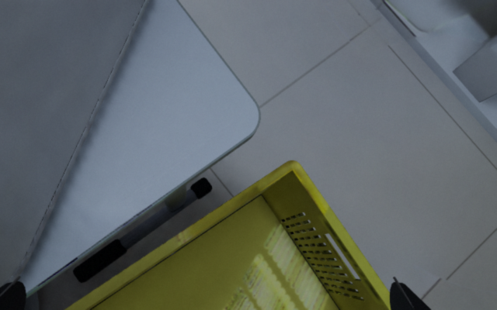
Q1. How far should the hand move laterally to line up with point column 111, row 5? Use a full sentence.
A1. The arm's lateral step to align the jaws with point column 111, row 5 is 123 mm left.

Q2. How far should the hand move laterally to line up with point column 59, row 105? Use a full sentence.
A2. The arm's lateral step to align the jaws with point column 59, row 105 is 159 mm left.

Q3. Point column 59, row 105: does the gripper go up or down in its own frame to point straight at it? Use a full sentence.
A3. To aim directly at point column 59, row 105, the end effector must shift, in its own frame, down.

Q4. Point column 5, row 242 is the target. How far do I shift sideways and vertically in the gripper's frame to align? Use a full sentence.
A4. The in-plane displacement from the gripper axis to point column 5, row 242 amounts to 199 mm left and 160 mm down.

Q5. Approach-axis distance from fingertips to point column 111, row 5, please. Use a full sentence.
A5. The gripper's remaining advance to be level with point column 111, row 5 is 359 mm.

